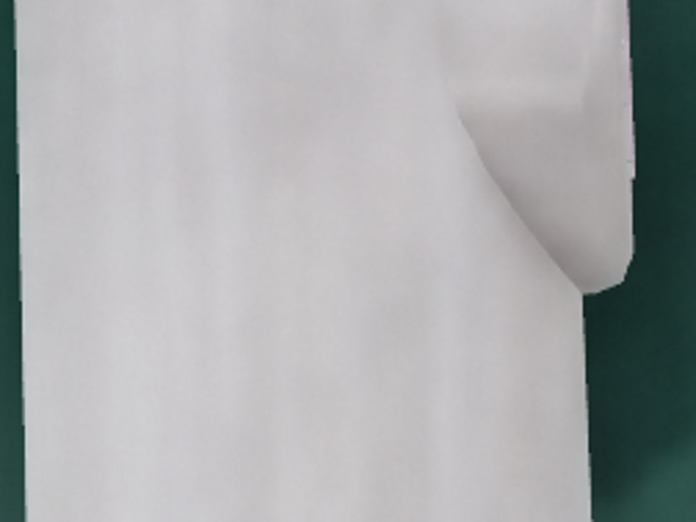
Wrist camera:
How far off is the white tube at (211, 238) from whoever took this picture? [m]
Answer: Looks like 0.128m.
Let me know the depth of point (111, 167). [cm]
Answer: Somewhere near 13.2cm.
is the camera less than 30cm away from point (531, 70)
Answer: Yes
